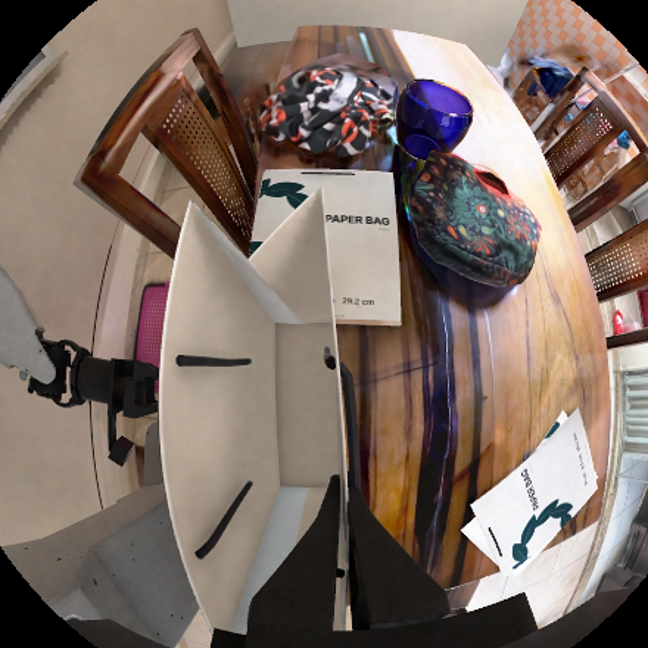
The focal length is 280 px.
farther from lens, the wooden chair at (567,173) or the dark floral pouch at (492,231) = The wooden chair
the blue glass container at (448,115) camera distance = 33.3 cm
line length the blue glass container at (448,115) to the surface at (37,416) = 141.9 cm
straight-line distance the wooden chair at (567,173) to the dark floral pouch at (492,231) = 57.1 cm
